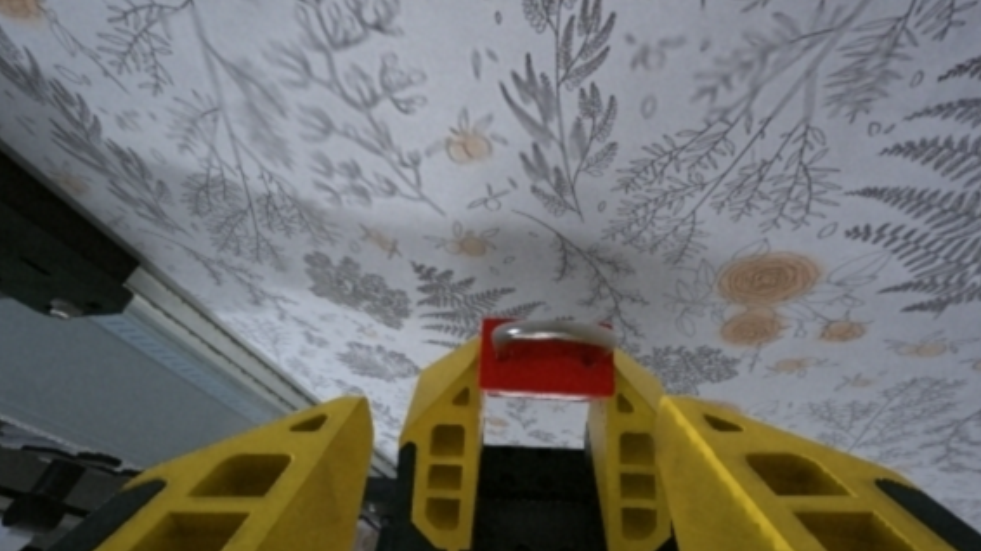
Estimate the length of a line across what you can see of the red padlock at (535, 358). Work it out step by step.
Physical size ≈ 3.8 cm
Edge pixels: (480, 355), (613, 363)
Size in pixels = sqrt((613 - 480)^2 + (363 - 355)^2) = 133 px
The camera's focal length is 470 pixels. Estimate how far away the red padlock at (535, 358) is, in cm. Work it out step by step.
Distance = focal length * physical size / size in pixels = 470 * 3.8 / 133 = 13.4 cm
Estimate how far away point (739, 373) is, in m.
0.271
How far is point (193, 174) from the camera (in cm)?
20.9
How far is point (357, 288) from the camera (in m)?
0.262
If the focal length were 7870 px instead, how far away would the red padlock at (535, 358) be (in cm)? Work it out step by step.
Distance = focal length * physical size / size in pixels = 7870 * 3.8 / 133 = 224.9 cm
